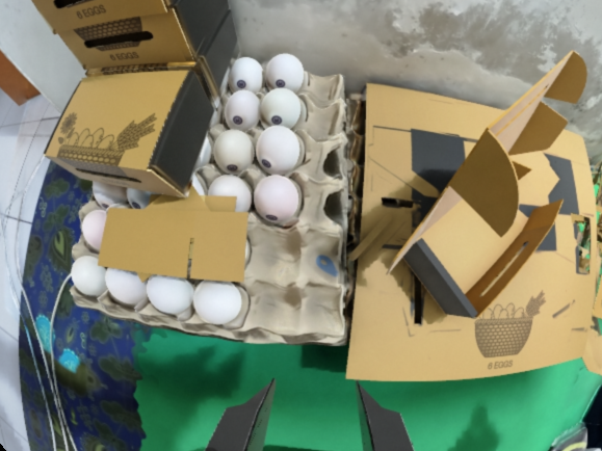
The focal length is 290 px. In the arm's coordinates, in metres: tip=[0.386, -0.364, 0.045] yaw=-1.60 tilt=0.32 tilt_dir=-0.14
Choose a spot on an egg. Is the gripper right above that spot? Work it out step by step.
Egg: pixel (213, 296)
Spot straight below the gripper: (314, 340)
Offset right in the image ~ -0.081 m
Offset up in the image ~ 0.038 m
Image right, in the arm's axes = (cos(yaw), sin(yaw)) = (cos(-1.60), sin(-1.60)) = (-0.029, -1.000)
Image up, in the arm's axes = (-sin(yaw), cos(yaw)) = (1.000, -0.029)
Move = offset right * image right + offset up * image up = -0.081 * (-0.029, -1.000) + 0.038 * (1.000, -0.029) = (0.040, 0.080) m
New position = tip + move = (0.386, -0.364) + (0.040, 0.080) = (0.426, -0.284) m
Length of the move = sqrt(0.040**2 + 0.080**2) = 0.089 m
Lined up (within 0.02 m)? 0.089 >= 0.02, so no
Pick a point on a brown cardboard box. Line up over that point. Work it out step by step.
Brown cardboard box: pixel (469, 255)
Spot straight below the gripper: (314, 340)
Offset right in the image ~ 0.173 m
Offset up in the image ~ 0.079 m
Image right, in the arm's axes = (cos(yaw), sin(yaw)) = (cos(-1.60), sin(-1.60)) = (-0.029, -1.000)
Image up, in the arm's axes = (-sin(yaw), cos(yaw)) = (1.000, -0.029)
Move = offset right * image right + offset up * image up = 0.173 * (-0.029, -1.000) + 0.079 * (1.000, -0.029) = (0.074, -0.175) m
New position = tip + move = (0.386, -0.364) + (0.074, -0.175) = (0.460, -0.539) m
Length of the move = sqrt(0.074**2 + (-0.175)**2) = 0.190 m
Lined up to begin with (within 0.02 m)? 0.190 >= 0.02, so no
